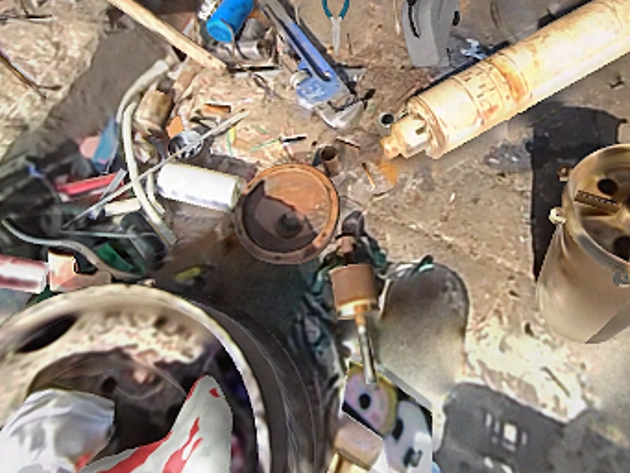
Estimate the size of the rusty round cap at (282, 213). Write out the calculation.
Real span ≈ 15.4 cm
Opposite edges: (234, 213), (339, 213)
Span in pixels = 339 - 234 = 105 px
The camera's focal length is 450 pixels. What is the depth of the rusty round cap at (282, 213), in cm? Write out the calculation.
Distance = focal length * real span / span in pixels = 450 * 15.4 / 105 = 66.0 cm
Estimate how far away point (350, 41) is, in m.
0.833
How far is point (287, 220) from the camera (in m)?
0.705
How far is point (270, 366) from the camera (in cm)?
55.5
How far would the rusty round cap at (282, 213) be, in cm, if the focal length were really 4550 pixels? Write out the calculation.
Distance = focal length * real span / span in pixels = 4550 * 15.4 / 105 = 667.3 cm
